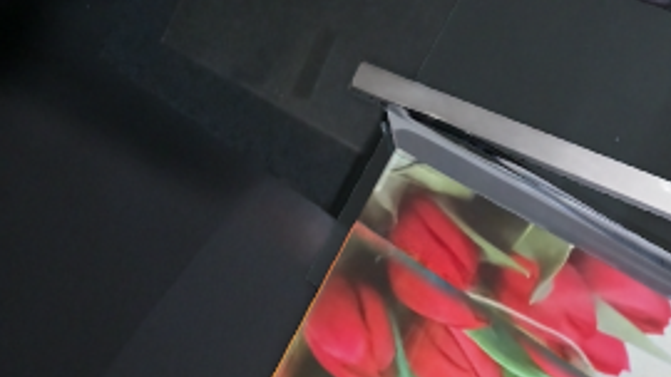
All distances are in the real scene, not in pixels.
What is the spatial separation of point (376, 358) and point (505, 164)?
0.777ft

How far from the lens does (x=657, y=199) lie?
0.649 m

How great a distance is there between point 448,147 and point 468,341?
195 mm

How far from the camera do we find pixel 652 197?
2.135ft

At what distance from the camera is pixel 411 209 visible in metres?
0.718

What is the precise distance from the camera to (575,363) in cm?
65.1

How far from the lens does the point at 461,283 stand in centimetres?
69.4

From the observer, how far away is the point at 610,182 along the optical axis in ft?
2.179

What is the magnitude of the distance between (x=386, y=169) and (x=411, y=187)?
32 mm

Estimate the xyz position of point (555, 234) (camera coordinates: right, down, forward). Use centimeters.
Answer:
(21.1, 4.6, 66.8)

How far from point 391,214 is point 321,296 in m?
0.117

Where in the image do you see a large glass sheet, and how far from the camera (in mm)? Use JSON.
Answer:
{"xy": [634, 70], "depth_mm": 669}

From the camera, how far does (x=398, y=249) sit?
28.32 inches

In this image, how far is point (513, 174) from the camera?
0.687 metres

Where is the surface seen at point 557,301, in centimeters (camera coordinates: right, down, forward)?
(21.4, 11.0, 66.1)
